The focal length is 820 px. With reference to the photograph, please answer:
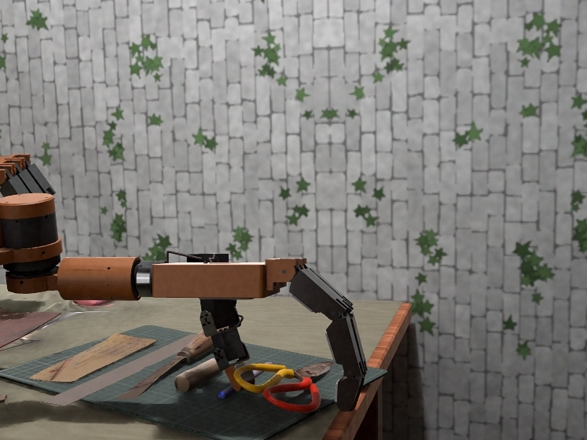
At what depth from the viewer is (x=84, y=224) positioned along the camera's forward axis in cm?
166.7

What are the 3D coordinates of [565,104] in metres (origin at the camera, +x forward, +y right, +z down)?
(1.403, 0.456, -0.193)

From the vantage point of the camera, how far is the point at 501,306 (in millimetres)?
1475

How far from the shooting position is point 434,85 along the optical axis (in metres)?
1.45

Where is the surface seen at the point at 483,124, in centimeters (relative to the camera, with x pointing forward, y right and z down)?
(144.1, 32.9, -16.5)

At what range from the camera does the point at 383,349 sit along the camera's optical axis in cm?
121.8

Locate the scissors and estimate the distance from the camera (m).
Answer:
(280,372), 1.012 m

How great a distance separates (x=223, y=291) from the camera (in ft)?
2.86

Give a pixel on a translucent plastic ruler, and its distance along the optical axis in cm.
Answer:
(165, 353), 118.6 cm

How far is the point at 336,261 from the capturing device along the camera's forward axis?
60.69 inches

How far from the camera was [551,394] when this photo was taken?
1474 millimetres

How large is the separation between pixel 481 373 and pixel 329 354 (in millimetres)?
434

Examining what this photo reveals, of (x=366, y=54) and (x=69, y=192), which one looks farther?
(x=69, y=192)

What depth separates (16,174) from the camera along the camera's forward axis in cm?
136.6

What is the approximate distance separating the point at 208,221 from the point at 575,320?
0.69 meters

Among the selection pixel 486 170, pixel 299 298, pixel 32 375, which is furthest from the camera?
pixel 486 170

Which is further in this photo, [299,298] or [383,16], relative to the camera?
[383,16]

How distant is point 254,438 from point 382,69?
2.637 feet

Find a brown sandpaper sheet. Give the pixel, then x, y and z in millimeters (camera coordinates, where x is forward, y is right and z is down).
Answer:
(70, 366), at (1127, -308, 203)

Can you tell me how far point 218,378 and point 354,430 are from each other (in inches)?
7.95

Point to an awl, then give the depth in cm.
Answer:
[198,374], 103.8 cm
